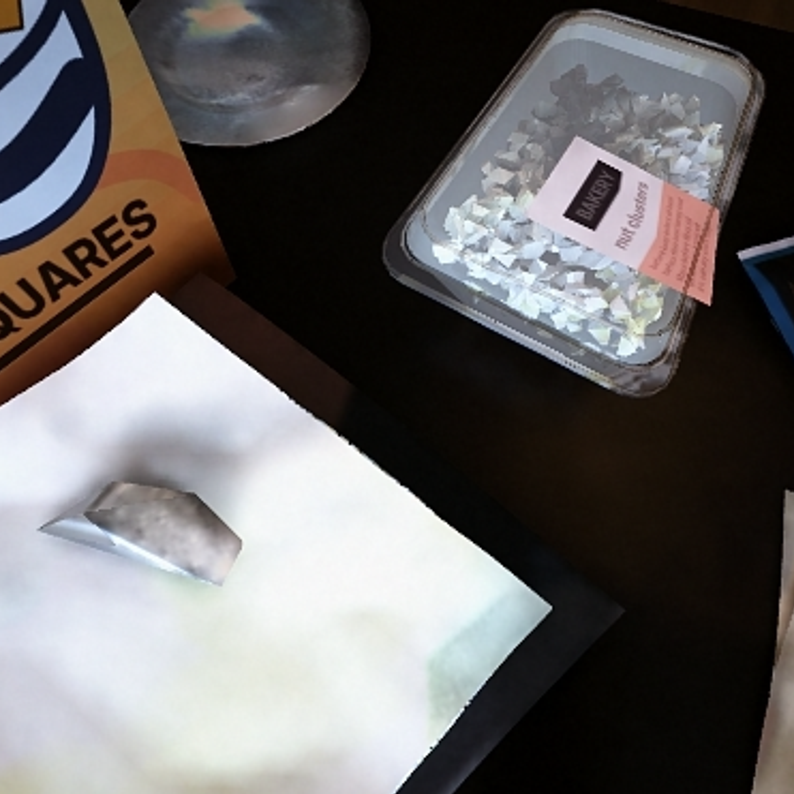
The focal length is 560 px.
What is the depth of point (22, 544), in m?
0.202
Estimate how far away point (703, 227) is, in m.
0.228
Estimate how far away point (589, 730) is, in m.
0.241
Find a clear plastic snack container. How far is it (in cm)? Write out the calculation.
Pixel: (653, 148)
Edge pixels: (472, 119), (718, 242)
Apparent span = sqrt((718 - 472)**2 + (242 - 119)**2) = 275 px
Physical span ~ 12.0 cm
Depth = focal length * physical span / apparent span = 560 * 12.0 / 275 = 24.4 cm
